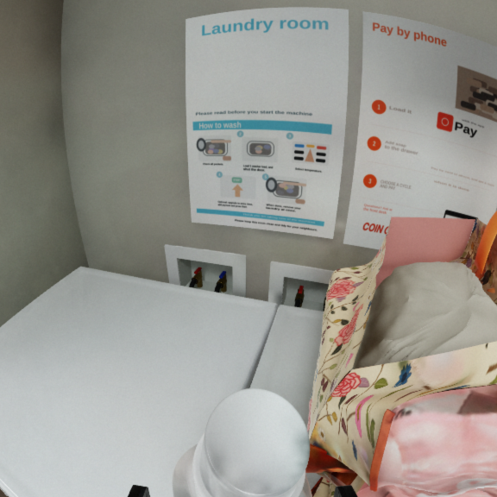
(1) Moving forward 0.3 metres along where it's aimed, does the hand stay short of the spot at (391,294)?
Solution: No.
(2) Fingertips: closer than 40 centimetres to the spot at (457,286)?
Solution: Yes.
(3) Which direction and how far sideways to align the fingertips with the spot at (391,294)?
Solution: Right: 189 millimetres.
